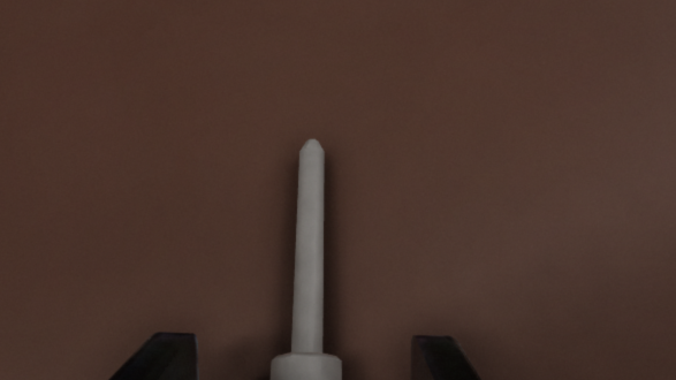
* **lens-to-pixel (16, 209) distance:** 106 mm
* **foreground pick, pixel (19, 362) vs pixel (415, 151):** pixel (19, 362)
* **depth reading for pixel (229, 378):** 91 mm
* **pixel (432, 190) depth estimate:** 112 mm
